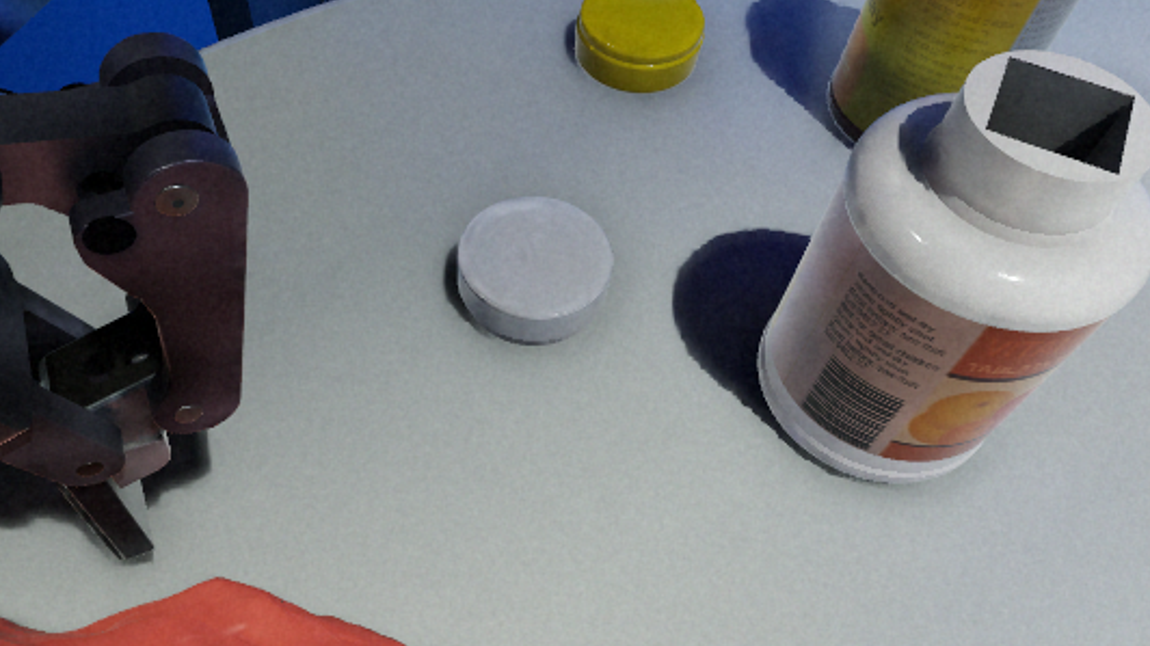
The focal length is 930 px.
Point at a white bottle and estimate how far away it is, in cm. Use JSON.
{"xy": [995, 284], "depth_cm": 16.0}
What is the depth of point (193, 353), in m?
0.140
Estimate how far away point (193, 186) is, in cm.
11.5
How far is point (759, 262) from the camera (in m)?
0.256
